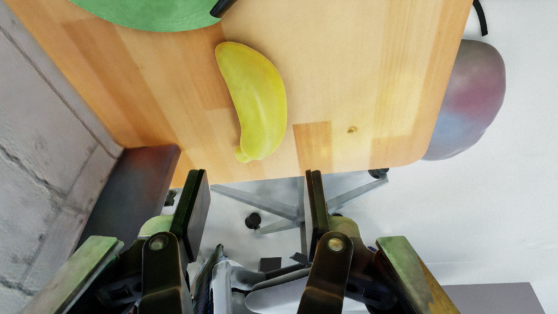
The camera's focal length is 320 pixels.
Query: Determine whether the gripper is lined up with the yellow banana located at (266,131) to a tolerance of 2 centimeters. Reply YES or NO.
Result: YES
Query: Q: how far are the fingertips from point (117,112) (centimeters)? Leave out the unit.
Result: 13.5
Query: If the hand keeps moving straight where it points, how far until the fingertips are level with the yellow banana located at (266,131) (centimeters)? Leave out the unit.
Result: 4.9
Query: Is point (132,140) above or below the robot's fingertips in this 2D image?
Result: above
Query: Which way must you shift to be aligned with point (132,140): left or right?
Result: left
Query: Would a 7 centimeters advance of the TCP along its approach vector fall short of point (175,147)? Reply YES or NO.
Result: YES
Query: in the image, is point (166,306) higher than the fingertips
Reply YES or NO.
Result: NO
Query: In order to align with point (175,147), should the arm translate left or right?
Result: left
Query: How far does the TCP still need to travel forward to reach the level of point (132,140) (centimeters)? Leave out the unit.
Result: 9.0
